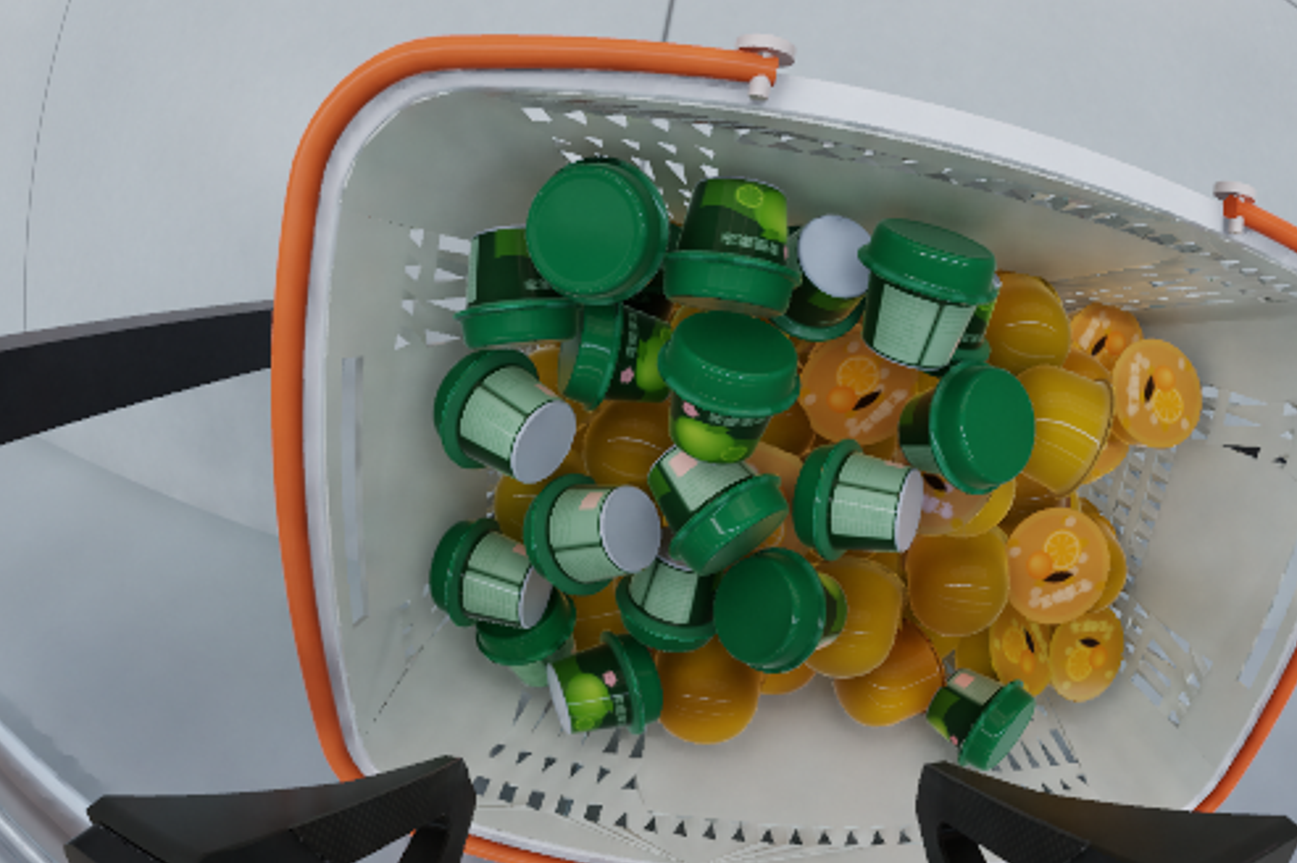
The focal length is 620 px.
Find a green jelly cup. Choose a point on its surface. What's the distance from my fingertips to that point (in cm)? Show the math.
Where the fingertips would meet: at (693, 803), depth ≈ 10.3 cm
Green jelly cup: at (732, 388), depth ≈ 22.5 cm
Forward = object depth − fingertip depth = 22.5 − 10.3 = 12.2 cm
Right of the fingertips ≈ 1.2 cm
Down from the fingertips ≈ -8.1 cm
Distance = √(forward² + right² + down²) = √(12.2² + 1.2² + (-8.1)²) = 14.7 cm
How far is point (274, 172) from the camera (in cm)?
40.4
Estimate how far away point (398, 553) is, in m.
0.243
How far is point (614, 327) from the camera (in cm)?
26.6
